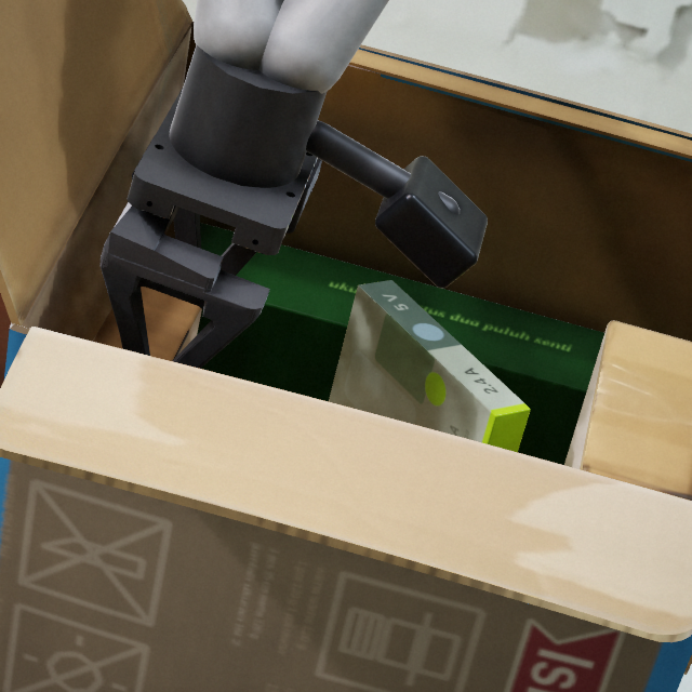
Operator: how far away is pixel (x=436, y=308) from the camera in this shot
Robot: 116.6 centimetres.
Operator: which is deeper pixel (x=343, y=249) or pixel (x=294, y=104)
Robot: That would be pixel (x=343, y=249).
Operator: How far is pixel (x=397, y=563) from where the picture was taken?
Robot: Maybe 80.7 centimetres.
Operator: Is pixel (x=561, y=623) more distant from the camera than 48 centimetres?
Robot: yes
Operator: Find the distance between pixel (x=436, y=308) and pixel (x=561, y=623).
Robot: That's roughly 25.0 centimetres.
